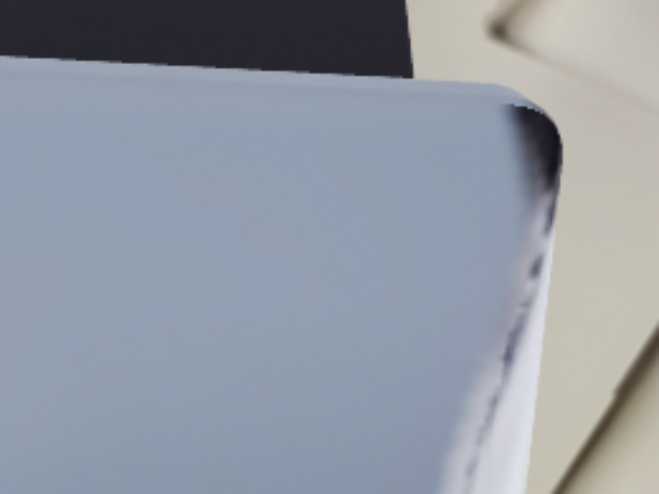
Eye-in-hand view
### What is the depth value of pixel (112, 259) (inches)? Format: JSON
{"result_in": 2.9}

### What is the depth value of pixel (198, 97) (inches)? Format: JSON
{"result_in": 2.8}

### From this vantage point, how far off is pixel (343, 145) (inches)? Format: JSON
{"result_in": 2.9}

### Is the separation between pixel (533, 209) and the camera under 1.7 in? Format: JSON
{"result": false}

